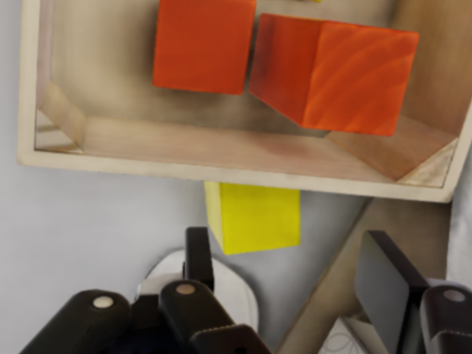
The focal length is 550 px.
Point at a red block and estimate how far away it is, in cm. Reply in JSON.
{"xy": [297, 52], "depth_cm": 16.0}
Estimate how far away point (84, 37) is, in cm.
19.3
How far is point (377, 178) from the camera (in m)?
0.170
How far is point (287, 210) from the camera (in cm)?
19.9
